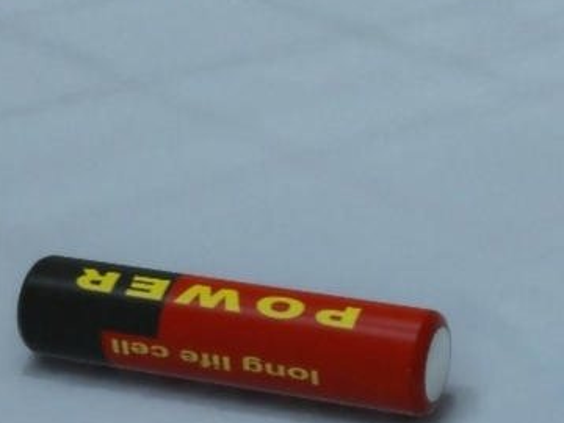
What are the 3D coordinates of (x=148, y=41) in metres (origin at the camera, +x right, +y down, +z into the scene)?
(-0.021, -0.027, 0.301)

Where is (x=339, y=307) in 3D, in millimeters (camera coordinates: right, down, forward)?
(5, 9, 181)

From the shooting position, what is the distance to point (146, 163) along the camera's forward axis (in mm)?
249

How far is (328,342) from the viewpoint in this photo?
0.179 metres

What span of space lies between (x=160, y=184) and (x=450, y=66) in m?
0.062

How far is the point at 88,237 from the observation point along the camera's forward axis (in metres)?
0.226

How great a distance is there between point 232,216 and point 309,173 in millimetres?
17

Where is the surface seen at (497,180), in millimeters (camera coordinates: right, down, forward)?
(28, -4, 240)

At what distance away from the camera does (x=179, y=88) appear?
27.8 cm

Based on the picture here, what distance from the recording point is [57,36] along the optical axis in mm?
305

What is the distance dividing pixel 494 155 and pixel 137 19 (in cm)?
8.6

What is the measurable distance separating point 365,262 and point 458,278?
0.011 metres

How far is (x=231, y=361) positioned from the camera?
183mm

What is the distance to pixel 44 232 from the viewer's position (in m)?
0.228

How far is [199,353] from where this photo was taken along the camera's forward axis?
7.26 inches

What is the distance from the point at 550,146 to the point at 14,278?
0.077 metres

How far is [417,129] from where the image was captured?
0.259 m
